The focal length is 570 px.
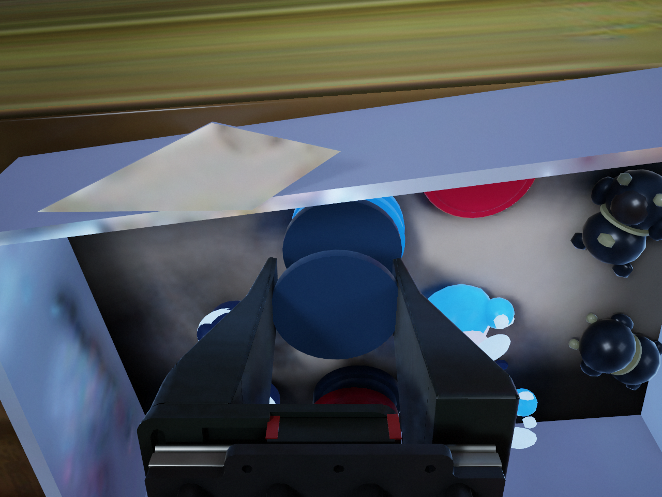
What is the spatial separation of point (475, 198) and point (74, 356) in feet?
0.57

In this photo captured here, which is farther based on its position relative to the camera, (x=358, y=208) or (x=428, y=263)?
(x=428, y=263)

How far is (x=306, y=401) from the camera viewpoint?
11.55 inches

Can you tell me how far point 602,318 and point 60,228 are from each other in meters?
0.23

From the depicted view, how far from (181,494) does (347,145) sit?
0.11 m

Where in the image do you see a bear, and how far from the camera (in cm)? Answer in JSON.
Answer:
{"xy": [633, 365], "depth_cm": 24.7}

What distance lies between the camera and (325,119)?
0.675 ft

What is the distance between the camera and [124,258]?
24.4 centimetres

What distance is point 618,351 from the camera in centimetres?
24.2

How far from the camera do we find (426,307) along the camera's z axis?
0.578 ft

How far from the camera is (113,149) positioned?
212 mm

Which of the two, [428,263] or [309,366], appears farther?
[309,366]

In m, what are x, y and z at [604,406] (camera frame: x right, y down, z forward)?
(0.141, 0.081, 0.294)

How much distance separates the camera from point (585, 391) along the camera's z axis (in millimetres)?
288

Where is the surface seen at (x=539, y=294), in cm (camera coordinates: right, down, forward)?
(9.3, 2.1, 25.4)

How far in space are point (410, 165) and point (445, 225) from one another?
0.246ft

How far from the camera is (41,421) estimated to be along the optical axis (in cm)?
20.9

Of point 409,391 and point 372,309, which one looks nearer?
point 409,391
